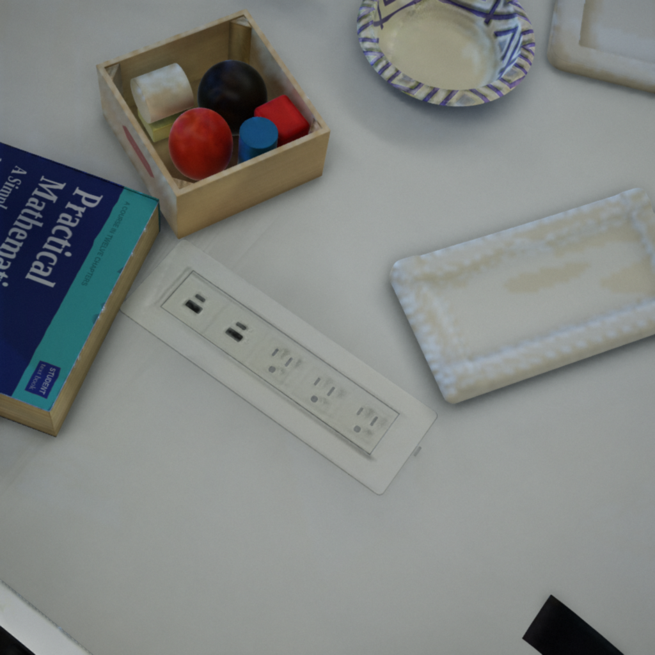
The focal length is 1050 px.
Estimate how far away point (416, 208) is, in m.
0.848
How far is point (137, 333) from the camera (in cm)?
77.5
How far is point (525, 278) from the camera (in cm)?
80.8
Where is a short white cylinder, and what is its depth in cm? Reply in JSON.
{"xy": [156, 99], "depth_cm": 80.3}
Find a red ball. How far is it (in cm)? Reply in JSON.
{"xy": [201, 154], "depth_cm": 78.9}
